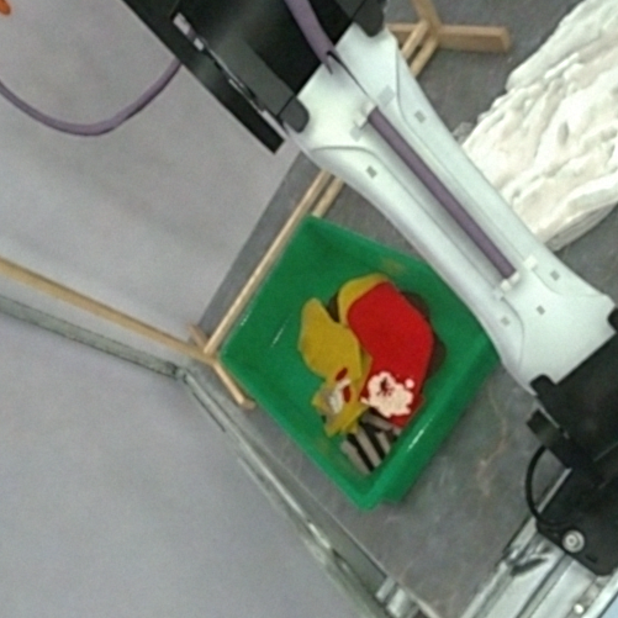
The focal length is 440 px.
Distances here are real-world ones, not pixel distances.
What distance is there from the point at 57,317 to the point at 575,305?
0.796 m

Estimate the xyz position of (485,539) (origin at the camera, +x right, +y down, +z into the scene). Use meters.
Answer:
(0.164, 0.216, 0.351)

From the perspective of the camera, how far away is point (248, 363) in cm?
70.1

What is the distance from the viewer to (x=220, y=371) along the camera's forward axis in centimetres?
73.7

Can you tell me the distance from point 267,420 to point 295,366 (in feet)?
0.289

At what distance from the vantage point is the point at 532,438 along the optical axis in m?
0.371

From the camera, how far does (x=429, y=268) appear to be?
0.481 m

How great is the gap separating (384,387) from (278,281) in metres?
0.269

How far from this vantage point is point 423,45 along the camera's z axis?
2.602 ft

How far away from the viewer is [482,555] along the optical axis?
13.57 inches

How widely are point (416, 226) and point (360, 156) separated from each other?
0.042m

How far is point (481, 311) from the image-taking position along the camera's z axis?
237mm

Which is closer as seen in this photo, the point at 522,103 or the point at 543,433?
the point at 543,433

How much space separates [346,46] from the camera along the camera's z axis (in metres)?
0.241

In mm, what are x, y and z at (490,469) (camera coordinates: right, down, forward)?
(177, 157, 383)

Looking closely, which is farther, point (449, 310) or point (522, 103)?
point (522, 103)

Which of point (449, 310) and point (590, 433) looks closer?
point (590, 433)
